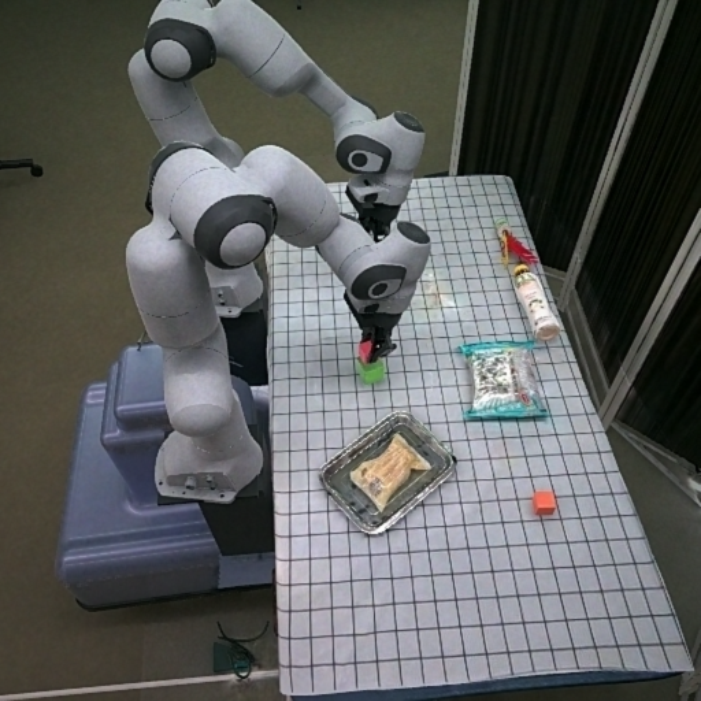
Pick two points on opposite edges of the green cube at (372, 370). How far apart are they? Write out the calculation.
Real size ≈ 6.2 cm
Edge pixels: (357, 370), (384, 370)
Apparent size = 384 - 357 = 27 px
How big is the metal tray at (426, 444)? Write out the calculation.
Real size ≈ 25.5 cm
Edge pixels: (341, 509), (431, 432)
Apparent size = sqrt((431 - 341)^2 + (509 - 432)^2) = 118 px
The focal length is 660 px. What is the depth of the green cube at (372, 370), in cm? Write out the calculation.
Distance from the camera = focal length * real size / apparent size = 660 * 6.2 / 27 = 151.6 cm
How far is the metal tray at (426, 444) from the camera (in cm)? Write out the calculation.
Distance from the camera = focal length * real size / apparent size = 660 * 25.5 / 118 = 142.6 cm
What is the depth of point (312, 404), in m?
1.484
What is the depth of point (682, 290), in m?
1.712
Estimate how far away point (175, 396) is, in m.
1.049
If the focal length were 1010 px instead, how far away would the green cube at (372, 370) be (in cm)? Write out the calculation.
Distance from the camera = focal length * real size / apparent size = 1010 * 6.2 / 27 = 231.9 cm
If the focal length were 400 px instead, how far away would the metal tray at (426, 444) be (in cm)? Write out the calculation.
Distance from the camera = focal length * real size / apparent size = 400 * 25.5 / 118 = 86.4 cm
